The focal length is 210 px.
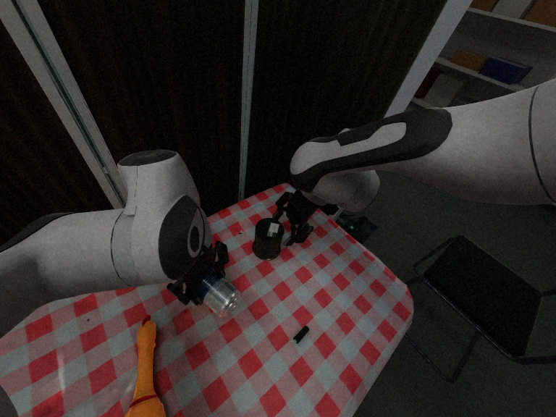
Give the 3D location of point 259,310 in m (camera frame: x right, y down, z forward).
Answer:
(-0.047, 0.260, 0.547)

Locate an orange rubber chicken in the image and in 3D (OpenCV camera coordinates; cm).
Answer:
(140, 401), at (-23.9, 33.6, 37.3)

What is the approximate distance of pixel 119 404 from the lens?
15.48 inches

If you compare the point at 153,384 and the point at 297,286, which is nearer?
the point at 153,384

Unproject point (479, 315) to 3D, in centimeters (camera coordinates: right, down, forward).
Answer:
(86.7, 45.9, 92.1)

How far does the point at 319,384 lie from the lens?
1.530 feet

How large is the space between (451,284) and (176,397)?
1.159 m

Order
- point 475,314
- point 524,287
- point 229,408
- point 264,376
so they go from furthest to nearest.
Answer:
1. point 524,287
2. point 475,314
3. point 264,376
4. point 229,408

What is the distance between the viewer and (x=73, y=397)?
39.6 centimetres

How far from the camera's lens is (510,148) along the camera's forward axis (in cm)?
18.3

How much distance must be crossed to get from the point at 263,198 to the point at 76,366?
2.043 ft

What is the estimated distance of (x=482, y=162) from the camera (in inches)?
7.81

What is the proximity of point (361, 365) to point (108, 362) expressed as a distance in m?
0.549

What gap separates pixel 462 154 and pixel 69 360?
0.727m

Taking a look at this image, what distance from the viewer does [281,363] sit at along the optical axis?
1.576 ft

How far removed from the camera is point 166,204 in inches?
9.81

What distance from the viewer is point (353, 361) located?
1.658ft

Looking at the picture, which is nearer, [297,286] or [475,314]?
[297,286]

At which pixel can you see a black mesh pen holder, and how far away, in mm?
[267, 238], 587 mm
